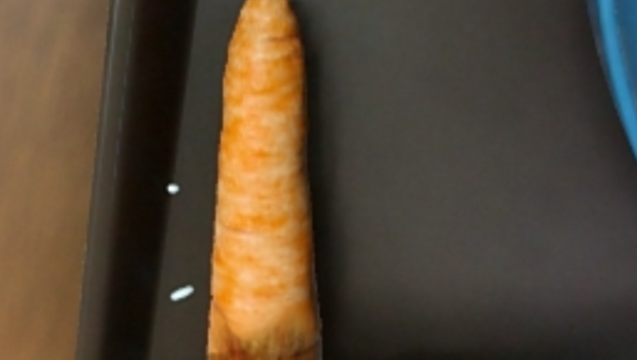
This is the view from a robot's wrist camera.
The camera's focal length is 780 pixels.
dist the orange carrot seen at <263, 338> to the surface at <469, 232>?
54 millimetres.
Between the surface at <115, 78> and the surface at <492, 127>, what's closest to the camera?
The surface at <115, 78>.
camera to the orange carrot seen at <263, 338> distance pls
159 millimetres.
